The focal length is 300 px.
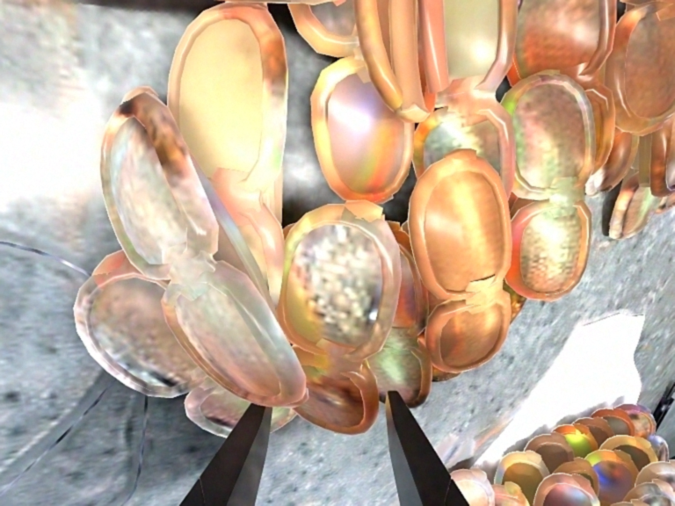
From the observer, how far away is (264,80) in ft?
0.26

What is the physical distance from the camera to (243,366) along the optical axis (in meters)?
0.09

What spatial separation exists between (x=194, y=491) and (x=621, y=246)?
31.6 centimetres

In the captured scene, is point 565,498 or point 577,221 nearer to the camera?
point 577,221

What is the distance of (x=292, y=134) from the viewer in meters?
0.12

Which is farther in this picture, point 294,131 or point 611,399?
point 611,399

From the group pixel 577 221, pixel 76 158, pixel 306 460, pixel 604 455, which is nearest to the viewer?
pixel 76 158

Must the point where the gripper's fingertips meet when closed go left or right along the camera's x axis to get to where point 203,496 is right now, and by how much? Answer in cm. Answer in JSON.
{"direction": "left", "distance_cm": 3.2}

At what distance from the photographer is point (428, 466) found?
8.8 cm

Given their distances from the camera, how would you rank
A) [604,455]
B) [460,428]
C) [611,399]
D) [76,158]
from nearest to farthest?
[76,158] < [460,428] < [604,455] < [611,399]

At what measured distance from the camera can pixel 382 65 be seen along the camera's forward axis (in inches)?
3.20

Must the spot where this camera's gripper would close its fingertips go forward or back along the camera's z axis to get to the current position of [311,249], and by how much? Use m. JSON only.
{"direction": "back", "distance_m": 0.026}

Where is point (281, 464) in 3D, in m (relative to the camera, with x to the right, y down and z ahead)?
(-0.031, 0.116, 0.167)

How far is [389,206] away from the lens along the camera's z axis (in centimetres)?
14.3

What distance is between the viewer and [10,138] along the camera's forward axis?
86 mm

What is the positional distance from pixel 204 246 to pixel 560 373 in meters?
0.31

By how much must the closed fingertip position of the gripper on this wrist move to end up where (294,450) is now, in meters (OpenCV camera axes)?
(-0.020, 0.052, 0.048)

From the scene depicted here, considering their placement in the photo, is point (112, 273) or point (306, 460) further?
point (306, 460)

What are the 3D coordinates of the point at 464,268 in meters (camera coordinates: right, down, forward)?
(0.050, 0.006, 0.119)

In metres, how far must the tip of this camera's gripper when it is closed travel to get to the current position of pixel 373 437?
0.10

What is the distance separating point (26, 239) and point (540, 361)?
0.32m

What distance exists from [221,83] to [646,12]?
0.589ft

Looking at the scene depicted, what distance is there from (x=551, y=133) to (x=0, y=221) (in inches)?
7.81

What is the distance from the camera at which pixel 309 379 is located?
0.368 feet

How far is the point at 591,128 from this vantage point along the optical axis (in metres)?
0.13

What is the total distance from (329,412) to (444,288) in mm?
68

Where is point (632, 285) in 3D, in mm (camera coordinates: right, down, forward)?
(262, 28, 270)
